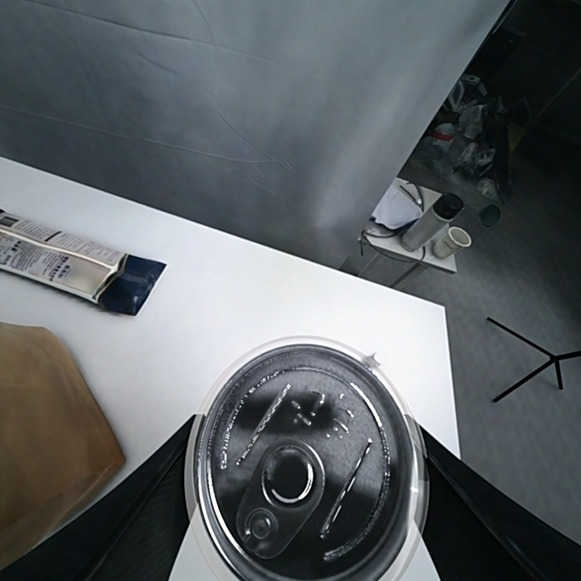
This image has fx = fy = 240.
**how much do i slide the jaws over and up or down so they're lined up on the food package at [69, 263]
[A] right: 0.335 metres, then down: 0.035 metres [B] left: 0.335 metres, then down: 0.035 metres [C] left: 0.335 metres, then up: 0.035 metres [D] right: 0.335 metres, then up: 0.035 metres**
C

**How far ahead along the tool axis is the food package at [69, 263] from the TCP?
[A] 0.284 metres [B] 0.440 metres**
A

